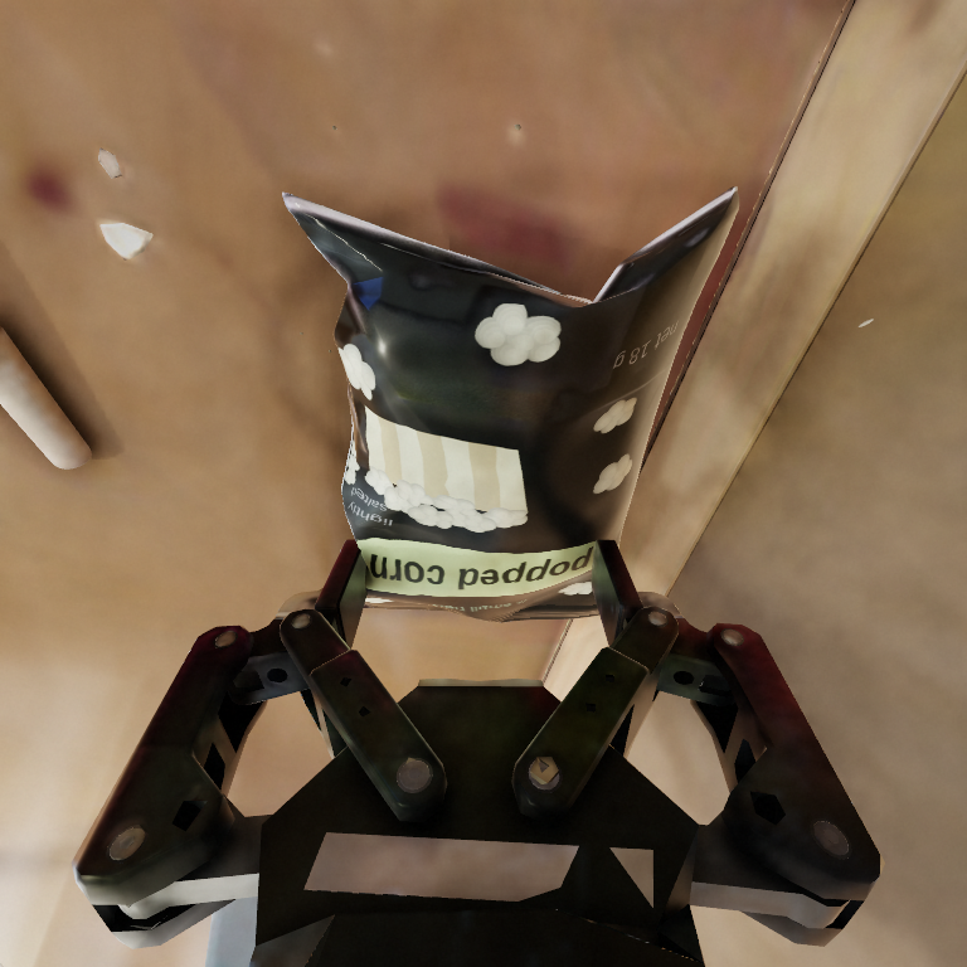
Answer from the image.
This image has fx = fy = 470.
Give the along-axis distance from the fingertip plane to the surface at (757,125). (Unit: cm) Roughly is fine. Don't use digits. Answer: three centimetres
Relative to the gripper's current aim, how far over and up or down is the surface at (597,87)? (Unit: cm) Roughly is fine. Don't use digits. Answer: right by three centimetres, up by fourteen centimetres
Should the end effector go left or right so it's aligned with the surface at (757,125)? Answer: right
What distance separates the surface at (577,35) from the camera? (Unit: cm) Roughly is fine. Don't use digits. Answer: thirteen centimetres
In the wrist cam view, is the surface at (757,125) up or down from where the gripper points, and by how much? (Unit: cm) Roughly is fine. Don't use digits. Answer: up by fourteen centimetres
